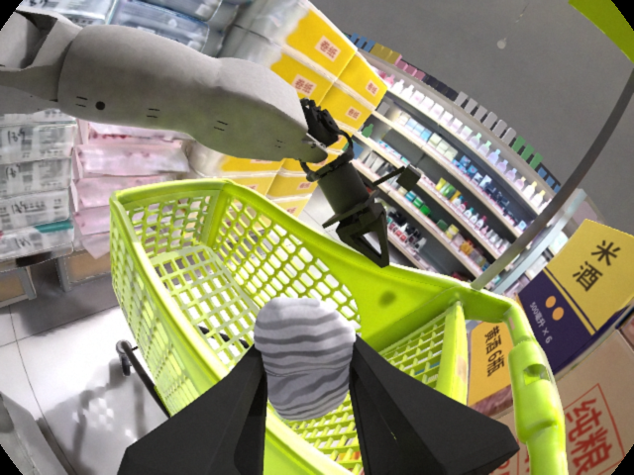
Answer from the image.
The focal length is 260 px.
sensor-to-lime green shopping basket located at (183, 367) distance: 189 mm.
the lime green shopping basket located at (183, 367) ↔ pixel (477, 371) distance: 624 mm.
nearer the camera, pixel (146, 210) or pixel (180, 355): Pixel (180, 355).
viewer distance to pixel (82, 211): 471 mm.
measured depth of pixel (278, 48): 481 mm.
